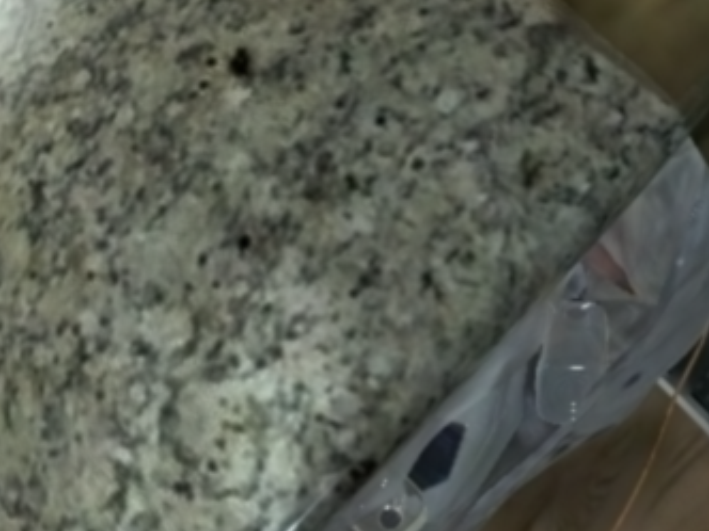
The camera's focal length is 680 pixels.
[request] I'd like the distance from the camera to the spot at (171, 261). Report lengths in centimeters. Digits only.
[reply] 23.2
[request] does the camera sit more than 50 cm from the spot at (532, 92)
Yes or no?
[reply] no
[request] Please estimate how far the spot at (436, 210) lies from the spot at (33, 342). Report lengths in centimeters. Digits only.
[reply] 15.8
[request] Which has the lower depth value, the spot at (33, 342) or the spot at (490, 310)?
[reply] spot at (490, 310)
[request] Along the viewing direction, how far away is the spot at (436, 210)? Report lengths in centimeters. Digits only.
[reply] 21.7
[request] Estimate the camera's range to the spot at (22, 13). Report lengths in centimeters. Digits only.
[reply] 26.9
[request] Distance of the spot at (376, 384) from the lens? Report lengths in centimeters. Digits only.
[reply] 21.1
